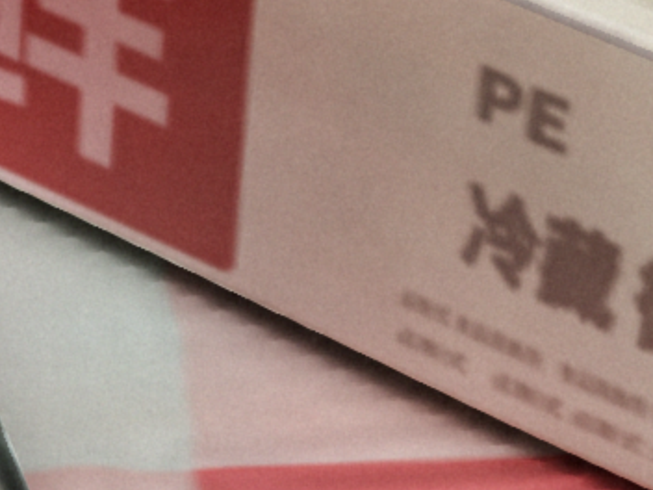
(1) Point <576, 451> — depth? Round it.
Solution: ~44 centimeters.
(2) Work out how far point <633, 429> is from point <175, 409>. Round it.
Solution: ~4 centimeters.
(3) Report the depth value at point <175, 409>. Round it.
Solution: ~45 centimeters.
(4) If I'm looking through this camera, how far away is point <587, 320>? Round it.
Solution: ~43 centimeters.
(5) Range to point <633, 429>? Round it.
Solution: ~44 centimeters.
